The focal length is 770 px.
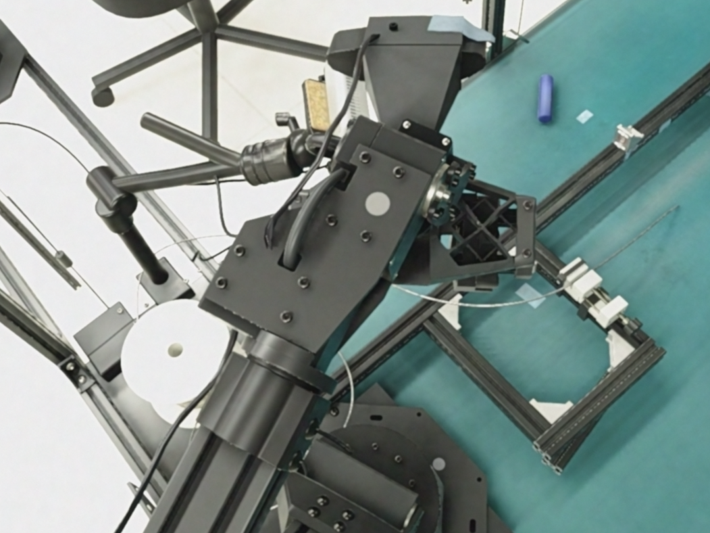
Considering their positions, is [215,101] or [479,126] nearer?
[479,126]

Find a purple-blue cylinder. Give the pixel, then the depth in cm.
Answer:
[546,83], 90.0 cm

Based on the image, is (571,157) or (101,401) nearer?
(101,401)

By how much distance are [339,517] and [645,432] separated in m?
0.34

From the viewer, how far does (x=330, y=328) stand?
0.32m

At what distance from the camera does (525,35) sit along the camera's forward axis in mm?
958

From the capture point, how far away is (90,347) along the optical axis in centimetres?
81.9

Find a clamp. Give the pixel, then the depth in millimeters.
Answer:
[592, 299], 739 millimeters

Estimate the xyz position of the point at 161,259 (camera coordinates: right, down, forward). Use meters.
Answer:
(-0.214, -0.008, 0.851)

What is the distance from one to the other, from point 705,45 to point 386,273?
0.75m

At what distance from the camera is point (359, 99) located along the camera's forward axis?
0.59m

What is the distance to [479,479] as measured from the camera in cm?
69.3

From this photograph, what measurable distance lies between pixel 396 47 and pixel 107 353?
19.94 inches

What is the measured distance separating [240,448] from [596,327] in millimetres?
543

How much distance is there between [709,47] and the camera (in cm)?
91.9

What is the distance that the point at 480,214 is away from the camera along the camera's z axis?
0.47 meters

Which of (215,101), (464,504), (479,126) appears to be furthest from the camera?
(215,101)

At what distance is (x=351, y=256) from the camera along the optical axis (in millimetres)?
328

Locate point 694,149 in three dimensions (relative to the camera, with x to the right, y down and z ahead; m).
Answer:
(0.377, -0.130, 0.858)
